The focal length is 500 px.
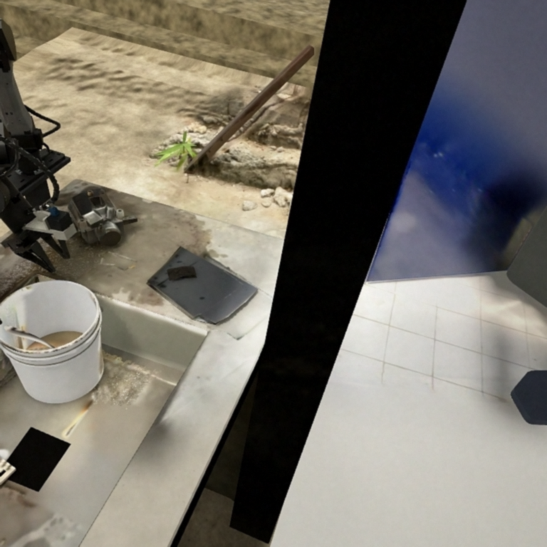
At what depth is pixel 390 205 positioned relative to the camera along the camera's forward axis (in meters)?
0.649

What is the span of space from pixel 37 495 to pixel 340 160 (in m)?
0.779

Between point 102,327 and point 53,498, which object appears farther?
point 102,327

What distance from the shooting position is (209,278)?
1098mm

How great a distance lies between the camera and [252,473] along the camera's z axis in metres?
1.276

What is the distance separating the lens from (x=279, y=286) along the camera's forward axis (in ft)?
2.673

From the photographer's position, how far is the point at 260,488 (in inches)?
51.77

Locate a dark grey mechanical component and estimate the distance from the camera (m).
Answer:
[100, 210], 1.131 m

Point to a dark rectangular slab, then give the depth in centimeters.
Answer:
(218, 302), 104.5 centimeters

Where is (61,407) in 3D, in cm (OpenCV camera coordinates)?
(-43.0, 27.2, 101.0)

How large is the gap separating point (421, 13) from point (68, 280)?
84.6 centimetres

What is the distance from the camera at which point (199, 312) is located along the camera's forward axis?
102.2 centimetres

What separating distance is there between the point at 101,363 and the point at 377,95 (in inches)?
31.15

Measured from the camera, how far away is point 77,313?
1.069 metres

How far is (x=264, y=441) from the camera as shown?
1.149 m

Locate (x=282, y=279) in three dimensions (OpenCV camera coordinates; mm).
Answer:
(14, 10, 802)

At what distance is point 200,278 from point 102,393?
1.039ft

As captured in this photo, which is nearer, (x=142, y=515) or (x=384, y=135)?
(x=384, y=135)

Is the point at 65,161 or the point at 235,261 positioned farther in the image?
the point at 65,161
